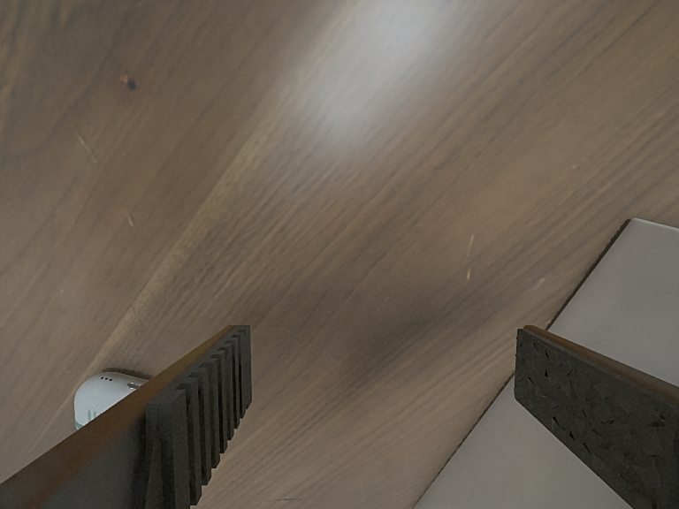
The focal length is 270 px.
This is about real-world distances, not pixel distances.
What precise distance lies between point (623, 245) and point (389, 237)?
3.95 inches

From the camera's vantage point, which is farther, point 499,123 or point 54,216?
point 54,216

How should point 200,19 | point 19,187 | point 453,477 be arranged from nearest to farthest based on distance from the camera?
point 200,19 → point 19,187 → point 453,477

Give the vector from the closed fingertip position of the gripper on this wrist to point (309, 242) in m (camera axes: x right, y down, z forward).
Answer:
(-0.027, -0.039, 0.045)

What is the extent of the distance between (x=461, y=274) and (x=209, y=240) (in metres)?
0.123

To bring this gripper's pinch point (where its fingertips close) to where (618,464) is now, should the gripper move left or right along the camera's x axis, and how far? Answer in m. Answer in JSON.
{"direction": "right", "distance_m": 0.041}

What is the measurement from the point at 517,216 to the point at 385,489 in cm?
21.0

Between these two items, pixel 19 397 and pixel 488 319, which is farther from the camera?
pixel 19 397

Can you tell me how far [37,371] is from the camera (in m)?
0.164

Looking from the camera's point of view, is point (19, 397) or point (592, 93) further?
point (19, 397)

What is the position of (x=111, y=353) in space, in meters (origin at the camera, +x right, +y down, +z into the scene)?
(-0.134, 0.058, 0.156)

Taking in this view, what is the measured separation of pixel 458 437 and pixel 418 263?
12.9cm

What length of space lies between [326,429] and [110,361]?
0.456ft

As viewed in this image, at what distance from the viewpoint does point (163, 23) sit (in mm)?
97

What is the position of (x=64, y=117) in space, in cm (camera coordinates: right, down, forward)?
(-11.4, -5.7, 11.0)

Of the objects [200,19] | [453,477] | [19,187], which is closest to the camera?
[200,19]

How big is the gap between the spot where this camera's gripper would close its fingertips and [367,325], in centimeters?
6.2

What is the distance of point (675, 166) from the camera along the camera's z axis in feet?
0.358

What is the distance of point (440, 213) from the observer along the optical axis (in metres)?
0.119

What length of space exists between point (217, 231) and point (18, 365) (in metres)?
0.164

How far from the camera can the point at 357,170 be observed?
114mm

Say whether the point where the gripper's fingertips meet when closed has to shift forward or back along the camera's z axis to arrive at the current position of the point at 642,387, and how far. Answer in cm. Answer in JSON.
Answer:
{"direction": "back", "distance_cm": 3.3}

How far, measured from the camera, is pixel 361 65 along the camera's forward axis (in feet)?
0.328

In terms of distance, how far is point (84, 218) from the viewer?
126 mm

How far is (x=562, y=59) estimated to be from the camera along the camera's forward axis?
0.319ft

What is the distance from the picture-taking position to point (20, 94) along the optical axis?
107mm

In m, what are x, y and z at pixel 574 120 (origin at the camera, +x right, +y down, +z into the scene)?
(0.092, -0.053, 0.104)
